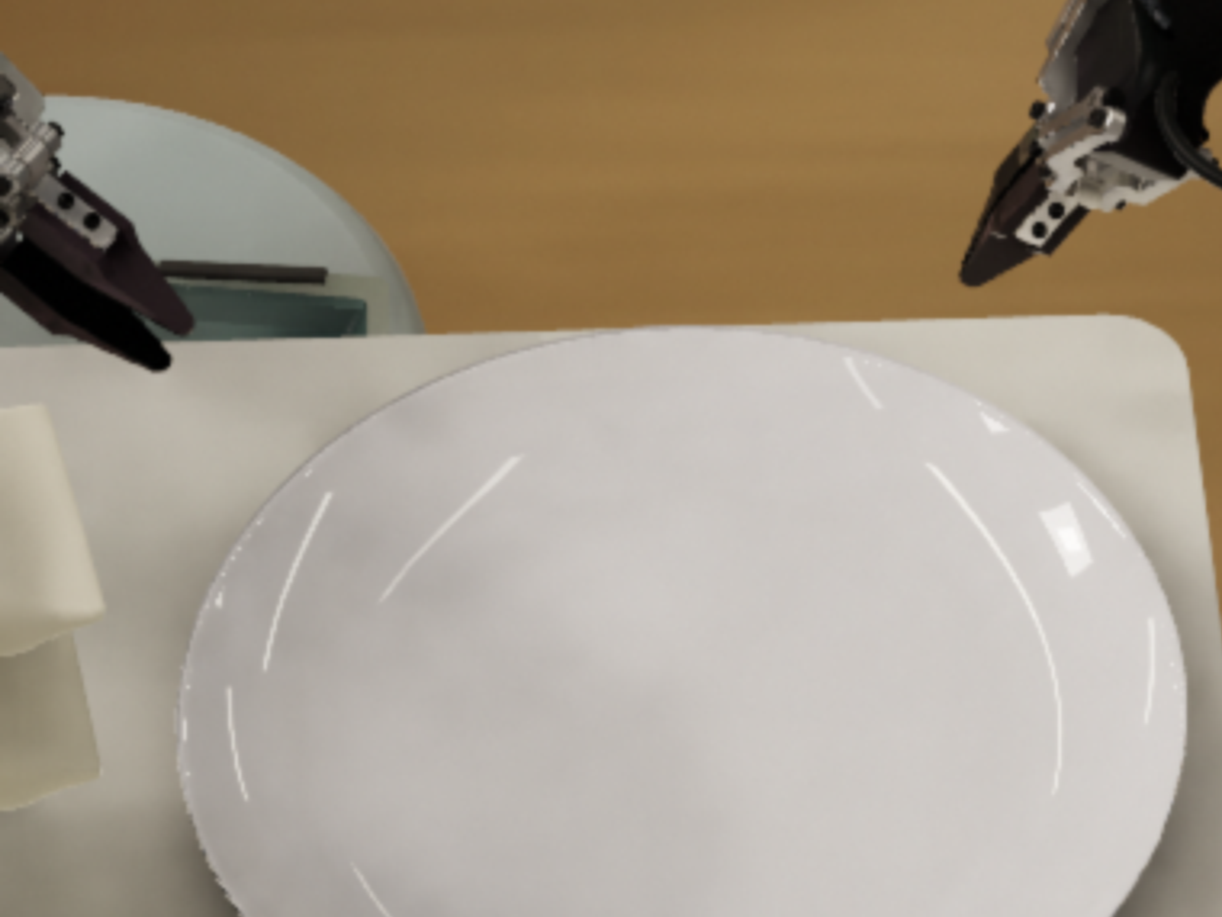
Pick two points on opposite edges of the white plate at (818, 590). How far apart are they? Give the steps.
Real size ≈ 30.8 cm
Edge pixels: (177, 717), (1186, 717)
Apparent size = 1186 - 177 = 1009 px
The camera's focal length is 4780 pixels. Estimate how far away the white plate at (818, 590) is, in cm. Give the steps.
Depth = focal length · real size / apparent size = 4780 · 30.8 / 1009 = 145.9 cm
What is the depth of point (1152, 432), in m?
1.572
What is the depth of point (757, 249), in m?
2.663
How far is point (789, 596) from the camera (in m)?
1.514
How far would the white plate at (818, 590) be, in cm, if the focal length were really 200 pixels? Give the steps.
Depth = focal length · real size / apparent size = 200 · 30.8 / 1009 = 6.1 cm
